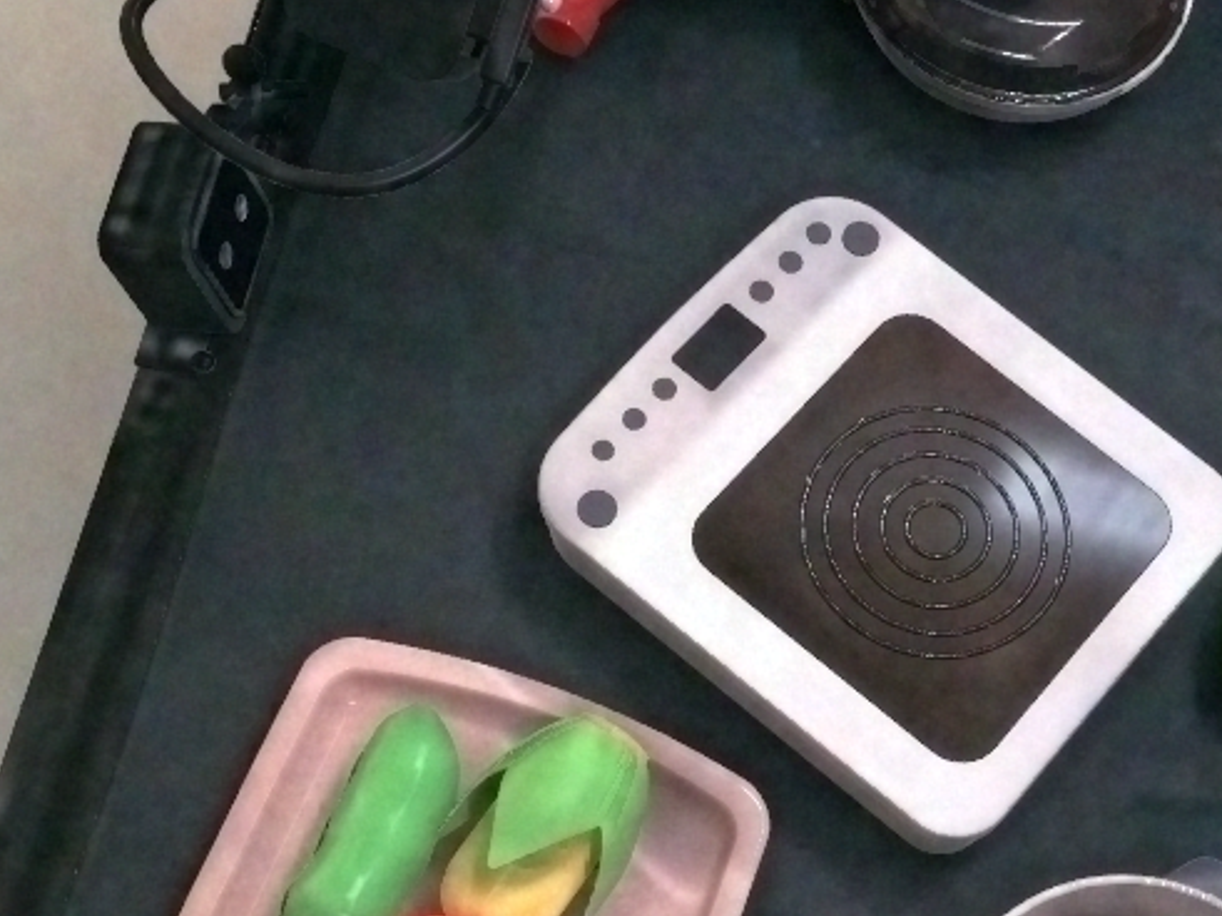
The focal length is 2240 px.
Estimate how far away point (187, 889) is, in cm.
64.9
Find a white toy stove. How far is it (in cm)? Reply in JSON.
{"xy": [752, 484], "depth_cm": 67.8}
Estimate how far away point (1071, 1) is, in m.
0.739
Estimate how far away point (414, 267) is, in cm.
72.9
